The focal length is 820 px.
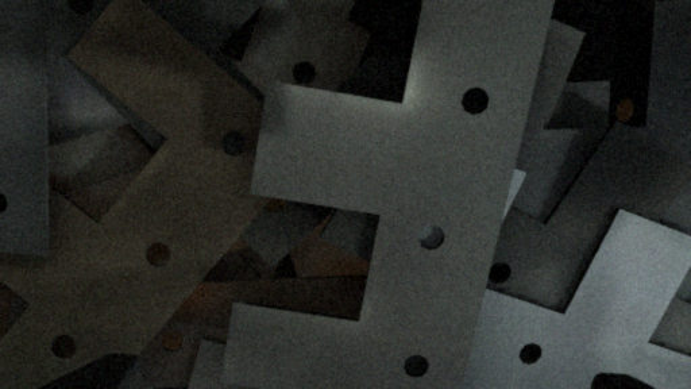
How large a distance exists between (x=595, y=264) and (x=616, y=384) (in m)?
0.07

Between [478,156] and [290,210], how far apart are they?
0.133 feet

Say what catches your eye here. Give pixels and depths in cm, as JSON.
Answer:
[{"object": "piled hinge leaf", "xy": [532, 276], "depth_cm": 17.2}]

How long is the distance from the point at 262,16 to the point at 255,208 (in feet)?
0.13

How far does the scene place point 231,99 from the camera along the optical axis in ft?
0.54

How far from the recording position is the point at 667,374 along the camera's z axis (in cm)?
18.3

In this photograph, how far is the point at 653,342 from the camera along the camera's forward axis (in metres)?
0.18

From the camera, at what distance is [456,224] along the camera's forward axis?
0.522ft

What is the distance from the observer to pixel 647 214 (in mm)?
171

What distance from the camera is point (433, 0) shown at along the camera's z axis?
0.484 ft

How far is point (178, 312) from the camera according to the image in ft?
0.58

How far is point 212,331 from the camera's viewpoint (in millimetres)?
179

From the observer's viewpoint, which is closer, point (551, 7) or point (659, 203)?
point (551, 7)

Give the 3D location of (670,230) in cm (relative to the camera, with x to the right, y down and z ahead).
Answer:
(6.7, 0.7, 17.1)

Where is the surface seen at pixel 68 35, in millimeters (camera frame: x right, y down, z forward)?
(-55, -31, 163)

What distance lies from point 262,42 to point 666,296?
0.334 ft
